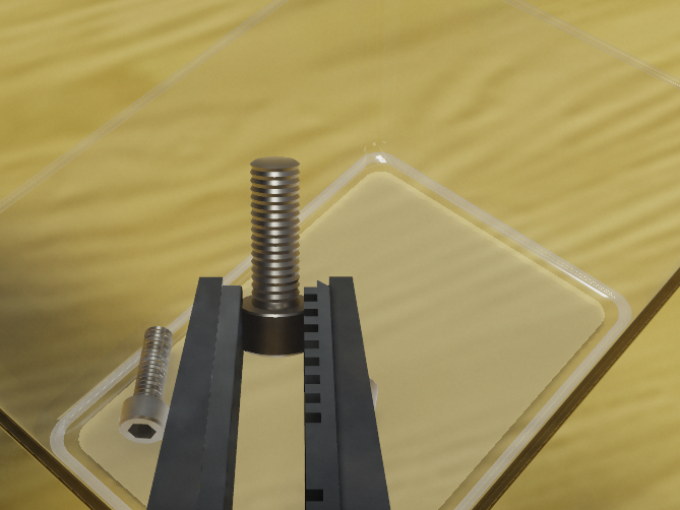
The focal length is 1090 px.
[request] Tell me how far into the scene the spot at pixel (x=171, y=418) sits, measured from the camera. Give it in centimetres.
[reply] About 13.5 cm from the camera.
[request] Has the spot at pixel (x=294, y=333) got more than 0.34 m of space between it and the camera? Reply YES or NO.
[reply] NO
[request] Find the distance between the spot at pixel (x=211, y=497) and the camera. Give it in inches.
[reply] It's 4.9 in away.
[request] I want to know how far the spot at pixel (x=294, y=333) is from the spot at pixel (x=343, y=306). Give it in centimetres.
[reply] I'd say 0.9 cm.
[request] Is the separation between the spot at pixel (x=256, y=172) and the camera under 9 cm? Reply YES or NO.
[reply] NO
